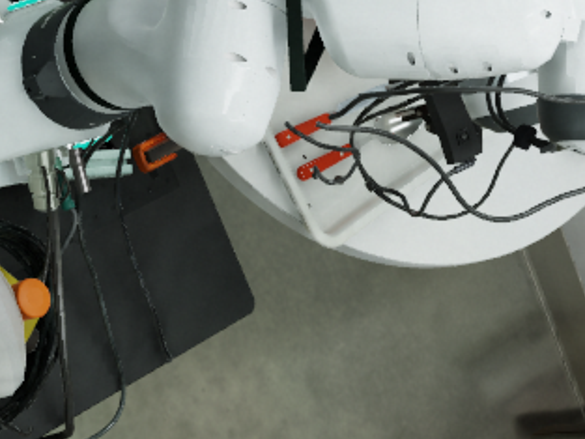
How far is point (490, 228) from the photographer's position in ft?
10.348

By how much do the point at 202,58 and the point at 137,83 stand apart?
10.5cm

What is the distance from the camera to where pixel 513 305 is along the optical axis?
13.617 ft

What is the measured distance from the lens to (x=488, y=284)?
4.124m

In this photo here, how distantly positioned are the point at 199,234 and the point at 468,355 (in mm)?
1426

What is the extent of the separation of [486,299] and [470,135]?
1404mm

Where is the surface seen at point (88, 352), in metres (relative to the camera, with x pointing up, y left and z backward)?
(-0.132, 0.203, -2.605)

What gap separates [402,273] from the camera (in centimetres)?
401.6

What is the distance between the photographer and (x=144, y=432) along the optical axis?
3.675m

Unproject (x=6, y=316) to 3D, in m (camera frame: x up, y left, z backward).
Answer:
(-0.090, 0.264, -2.412)

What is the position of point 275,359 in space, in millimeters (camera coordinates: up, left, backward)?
(-206, 25, -3838)

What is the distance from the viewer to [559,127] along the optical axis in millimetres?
2227

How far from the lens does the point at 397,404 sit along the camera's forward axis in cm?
397.1

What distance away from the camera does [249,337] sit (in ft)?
12.513

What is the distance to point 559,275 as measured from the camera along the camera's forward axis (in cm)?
414.8
